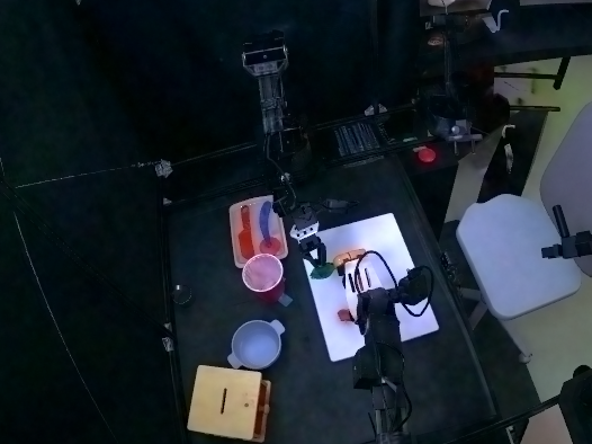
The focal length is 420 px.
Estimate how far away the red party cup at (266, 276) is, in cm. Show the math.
Physical span ≈ 11.4 cm
Edge pixels: (248, 260), (283, 290)
Apparent span = sqrt((283 - 248)^2 + (290 - 260)^2) = 46 px
Depth = focal length * physical span / apparent span = 420 * 11.4 / 46 = 104.1 cm
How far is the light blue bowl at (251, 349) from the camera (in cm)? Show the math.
Physical span ≈ 12.0 cm
Edge pixels: (231, 342), (281, 345)
Apparent span = sqrt((281 - 231)^2 + (345 - 342)^2) = 50 px
Depth = focal length * physical span / apparent span = 420 * 12.0 / 50 = 100.8 cm
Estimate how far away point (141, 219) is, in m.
1.08
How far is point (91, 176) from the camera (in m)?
0.82
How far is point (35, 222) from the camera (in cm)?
54.0
